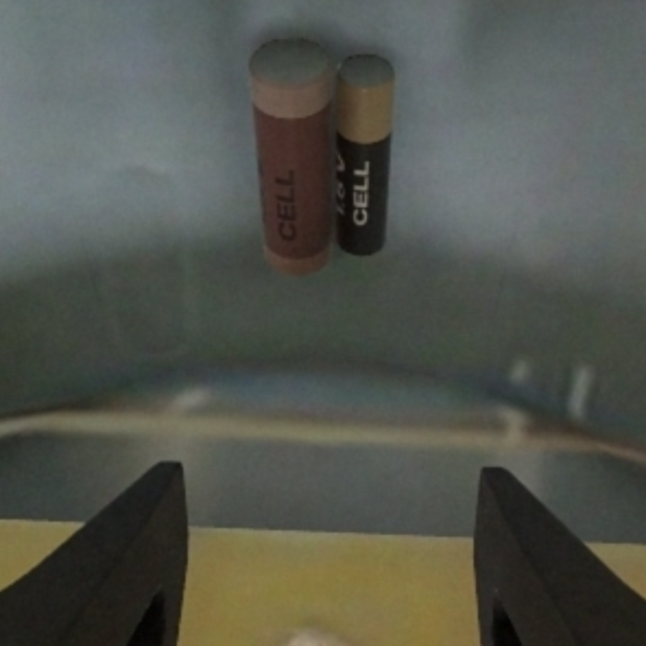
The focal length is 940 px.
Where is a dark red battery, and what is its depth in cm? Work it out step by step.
Pixel: (306, 180)
Opposite edges: (255, 156), (331, 156)
Span in the image = 331 - 255 = 76 px
Real span: about 1.4 cm
Distance from the camera = focal length * real span / span in the image = 940 * 1.4 / 76 = 17.3 cm
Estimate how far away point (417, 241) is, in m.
0.201
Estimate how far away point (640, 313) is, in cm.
18.6
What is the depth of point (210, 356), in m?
0.234
